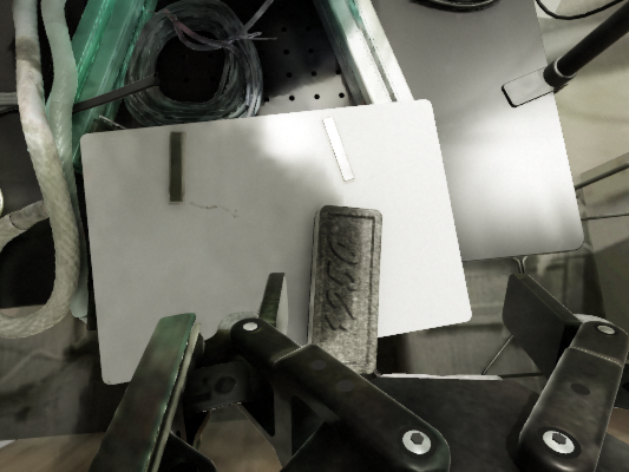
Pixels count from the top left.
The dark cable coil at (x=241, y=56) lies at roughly 38 cm from the camera.
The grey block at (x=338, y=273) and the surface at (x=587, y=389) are 23 cm apart.
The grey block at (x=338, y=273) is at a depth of 31 cm.
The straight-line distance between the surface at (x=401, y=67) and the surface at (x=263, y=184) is 22 cm.
